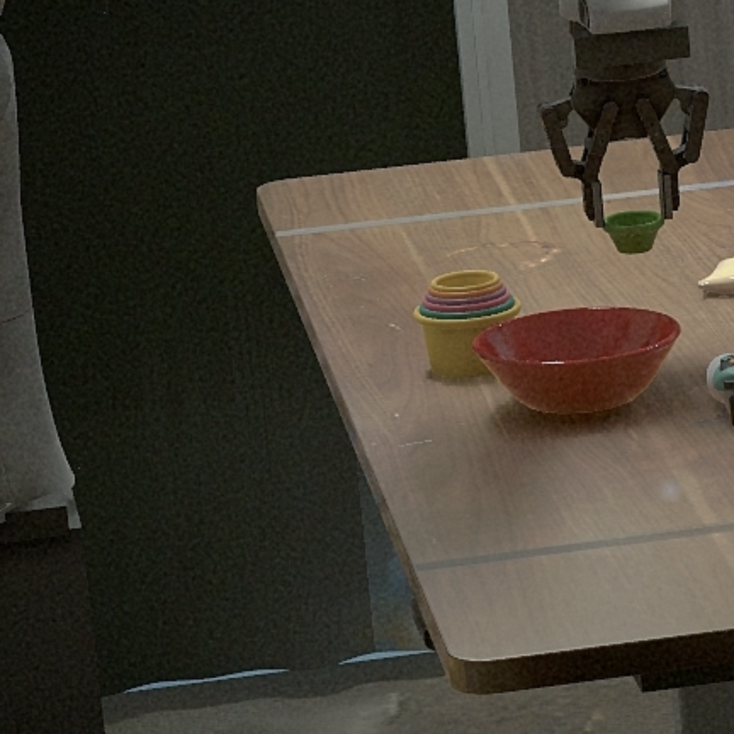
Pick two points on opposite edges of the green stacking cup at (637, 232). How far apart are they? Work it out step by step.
Actual size ~ 4.2 cm
Opposite edges: (604, 232), (657, 232)
Size in the image = 657 - 604 = 53 px
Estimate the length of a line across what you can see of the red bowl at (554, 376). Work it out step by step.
Actual size ~ 14.1 cm
Opposite edges: (482, 361), (664, 361)
Size in the image = 664 - 482 = 182 px
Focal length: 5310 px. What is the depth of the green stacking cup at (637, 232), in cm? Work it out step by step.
Distance = focal length * actual size / size in the image = 5310 * 4.2 / 53 = 420.8 cm
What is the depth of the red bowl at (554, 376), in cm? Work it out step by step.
Distance = focal length * actual size / size in the image = 5310 * 14.1 / 182 = 411.4 cm
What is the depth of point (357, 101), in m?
6.129
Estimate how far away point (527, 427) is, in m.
4.109
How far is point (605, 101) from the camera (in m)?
4.190
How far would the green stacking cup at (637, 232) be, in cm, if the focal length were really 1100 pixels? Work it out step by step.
Distance = focal length * actual size / size in the image = 1100 * 4.2 / 53 = 87.2 cm
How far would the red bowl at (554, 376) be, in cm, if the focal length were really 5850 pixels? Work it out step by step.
Distance = focal length * actual size / size in the image = 5850 * 14.1 / 182 = 453.2 cm
